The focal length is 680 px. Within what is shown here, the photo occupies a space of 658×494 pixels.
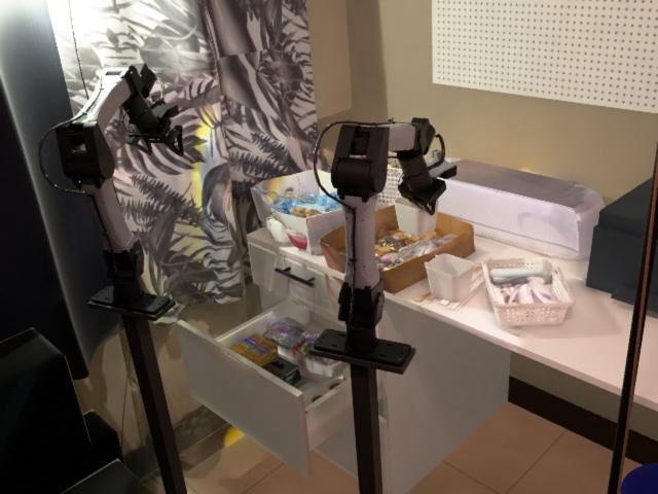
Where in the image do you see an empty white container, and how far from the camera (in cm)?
[441, 275], 155.5 cm

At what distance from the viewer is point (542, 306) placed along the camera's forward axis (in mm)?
1440

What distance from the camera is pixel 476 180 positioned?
1878 mm

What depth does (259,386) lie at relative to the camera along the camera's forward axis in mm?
1687

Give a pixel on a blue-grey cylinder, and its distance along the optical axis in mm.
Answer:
[506, 276], 1603 mm

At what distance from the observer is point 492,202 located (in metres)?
1.813

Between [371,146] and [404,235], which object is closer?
[371,146]

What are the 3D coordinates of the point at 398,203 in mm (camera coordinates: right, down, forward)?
(175, -110, 1723)

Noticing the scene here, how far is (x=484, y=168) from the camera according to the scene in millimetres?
1958

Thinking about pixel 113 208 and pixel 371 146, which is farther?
pixel 113 208

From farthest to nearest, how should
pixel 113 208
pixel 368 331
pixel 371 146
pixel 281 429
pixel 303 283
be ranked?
1. pixel 303 283
2. pixel 281 429
3. pixel 113 208
4. pixel 368 331
5. pixel 371 146

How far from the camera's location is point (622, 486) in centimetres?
164.0

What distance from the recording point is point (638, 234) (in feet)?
4.856

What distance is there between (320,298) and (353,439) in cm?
45.6

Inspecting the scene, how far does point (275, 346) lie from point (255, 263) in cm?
24.9

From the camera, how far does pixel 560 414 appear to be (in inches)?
88.28

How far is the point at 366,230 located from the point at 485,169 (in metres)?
0.759

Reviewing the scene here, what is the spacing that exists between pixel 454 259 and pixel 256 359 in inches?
26.52

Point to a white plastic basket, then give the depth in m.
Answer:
(544, 260), 1.628 m

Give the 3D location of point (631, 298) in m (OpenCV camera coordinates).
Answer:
(0.655, 0.112, 1.480)
